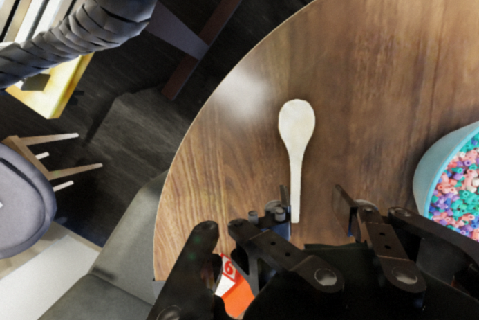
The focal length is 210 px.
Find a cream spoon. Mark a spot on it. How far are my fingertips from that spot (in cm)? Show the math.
Where the fingertips would meet: at (307, 197), depth: about 17.1 cm
Cream spoon: at (292, 135), depth: about 22.1 cm
Forward = object depth - fingertip depth = 22.1 - 17.1 = 5.0 cm
Right of the fingertips: about -0.6 cm
Down from the fingertips: about -5.7 cm
Distance = sqrt(forward^2 + right^2 + down^2) = sqrt(5.0^2 + (-0.6)^2 + (-5.7)^2) = 7.6 cm
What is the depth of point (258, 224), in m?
0.12
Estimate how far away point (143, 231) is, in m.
0.87
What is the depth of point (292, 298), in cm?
7.3
